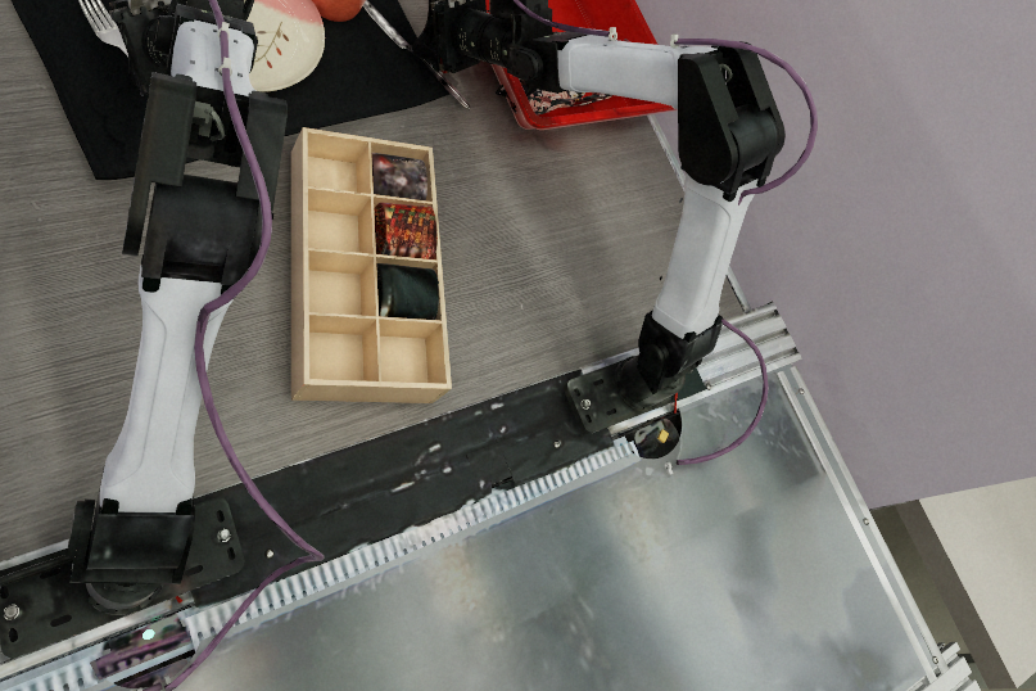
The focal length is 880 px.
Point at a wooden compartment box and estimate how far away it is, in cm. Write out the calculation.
Pixel: (331, 192)
Endpoints: (291, 265), (441, 265)
Apparent size = 441 − 291 = 150 px
Actual size ≈ 16.8 cm
Depth = focal length × actual size ÷ apparent size = 880 × 16.8 ÷ 150 = 98.6 cm
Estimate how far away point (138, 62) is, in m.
0.909
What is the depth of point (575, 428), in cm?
105.7
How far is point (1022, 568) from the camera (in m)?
1.283
